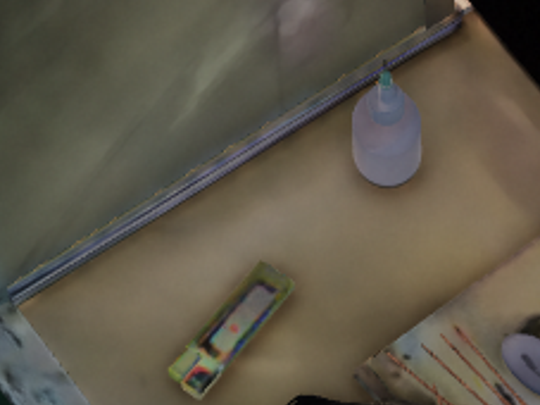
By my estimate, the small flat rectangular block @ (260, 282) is 2.80 m from the camera.
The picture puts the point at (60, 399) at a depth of 2.78 m.
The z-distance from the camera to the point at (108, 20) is 2.61 m.
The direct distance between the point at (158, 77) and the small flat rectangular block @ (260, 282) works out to 0.16 m.
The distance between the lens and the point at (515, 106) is 2.86 m.
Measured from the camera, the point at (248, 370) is 2.79 m away.
